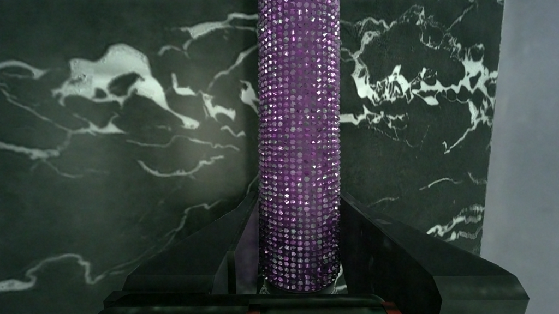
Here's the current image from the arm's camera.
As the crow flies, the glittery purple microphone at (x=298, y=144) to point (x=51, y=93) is 11 cm.
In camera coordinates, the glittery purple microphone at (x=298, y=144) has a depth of 9 cm.
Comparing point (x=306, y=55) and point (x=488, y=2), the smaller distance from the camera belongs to point (x=306, y=55).
